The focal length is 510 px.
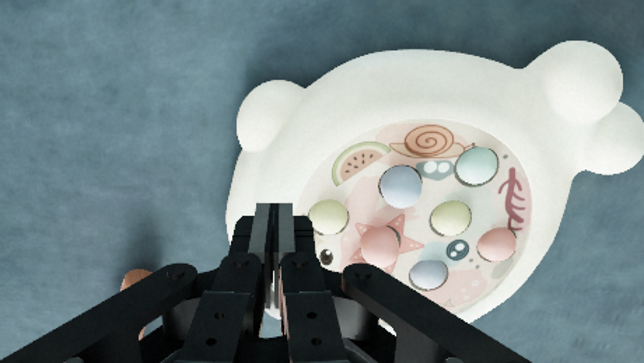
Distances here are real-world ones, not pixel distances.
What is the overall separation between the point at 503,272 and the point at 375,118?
13.2 cm

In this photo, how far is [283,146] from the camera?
0.960ft

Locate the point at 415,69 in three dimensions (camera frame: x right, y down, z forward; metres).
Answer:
(0.049, -0.059, 0.278)

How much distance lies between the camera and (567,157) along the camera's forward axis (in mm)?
296

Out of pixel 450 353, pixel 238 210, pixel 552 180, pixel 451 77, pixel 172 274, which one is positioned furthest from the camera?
pixel 238 210

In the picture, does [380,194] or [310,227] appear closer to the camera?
[310,227]

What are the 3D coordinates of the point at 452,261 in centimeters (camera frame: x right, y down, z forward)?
(8.0, 4.9, 32.0)

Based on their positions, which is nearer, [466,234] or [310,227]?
[310,227]

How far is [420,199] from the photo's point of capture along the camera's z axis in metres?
0.300

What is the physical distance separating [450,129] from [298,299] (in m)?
0.181

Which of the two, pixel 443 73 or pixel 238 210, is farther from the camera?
pixel 238 210

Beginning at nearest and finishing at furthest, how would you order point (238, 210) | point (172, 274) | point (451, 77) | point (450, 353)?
point (450, 353)
point (172, 274)
point (451, 77)
point (238, 210)

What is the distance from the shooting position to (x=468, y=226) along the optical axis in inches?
12.21

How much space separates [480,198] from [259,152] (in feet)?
0.431

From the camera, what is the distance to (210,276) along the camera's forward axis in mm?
152

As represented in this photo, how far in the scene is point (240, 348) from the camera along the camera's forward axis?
0.116 m

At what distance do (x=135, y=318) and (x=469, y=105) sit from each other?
0.679 feet

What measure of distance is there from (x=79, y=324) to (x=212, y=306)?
0.034 meters

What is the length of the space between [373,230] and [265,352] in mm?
192

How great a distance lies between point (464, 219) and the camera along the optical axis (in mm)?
299

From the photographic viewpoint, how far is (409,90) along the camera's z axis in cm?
27.4

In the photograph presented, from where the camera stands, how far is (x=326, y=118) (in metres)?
0.282

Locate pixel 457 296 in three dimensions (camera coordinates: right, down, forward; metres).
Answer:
(0.086, 0.074, 0.332)
